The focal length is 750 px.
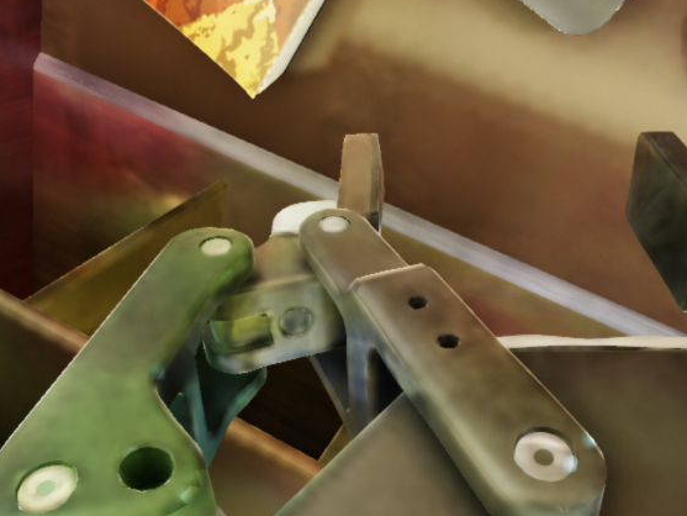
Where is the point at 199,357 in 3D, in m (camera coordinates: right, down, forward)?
(-0.025, 0.017, 0.129)

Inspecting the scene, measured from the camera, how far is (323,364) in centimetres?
12.6

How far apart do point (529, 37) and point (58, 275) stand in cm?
31.1

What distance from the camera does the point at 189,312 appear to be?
0.101 meters

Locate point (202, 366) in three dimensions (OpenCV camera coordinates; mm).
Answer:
(-24, 18, 127)

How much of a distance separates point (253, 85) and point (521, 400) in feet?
0.806

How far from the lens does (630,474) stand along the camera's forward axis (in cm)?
7.9

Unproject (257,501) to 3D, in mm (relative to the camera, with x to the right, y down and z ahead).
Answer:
(-28, 80, 249)

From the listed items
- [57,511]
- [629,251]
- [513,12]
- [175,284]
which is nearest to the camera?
[57,511]

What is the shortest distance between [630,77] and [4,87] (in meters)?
0.296

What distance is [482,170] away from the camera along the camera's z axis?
311mm

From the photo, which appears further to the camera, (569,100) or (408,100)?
(408,100)

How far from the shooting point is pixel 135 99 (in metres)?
0.371

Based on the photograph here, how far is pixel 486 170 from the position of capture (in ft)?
1.017

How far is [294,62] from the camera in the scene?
1.070 ft

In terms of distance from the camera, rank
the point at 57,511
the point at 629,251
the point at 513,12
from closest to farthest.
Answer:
the point at 57,511 → the point at 513,12 → the point at 629,251

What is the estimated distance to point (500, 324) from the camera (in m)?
0.334

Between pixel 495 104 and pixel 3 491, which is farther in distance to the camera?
pixel 495 104

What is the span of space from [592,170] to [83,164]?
0.863 ft

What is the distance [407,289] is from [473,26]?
0.707ft

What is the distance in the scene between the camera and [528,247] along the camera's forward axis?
12.49 inches

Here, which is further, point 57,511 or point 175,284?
point 175,284
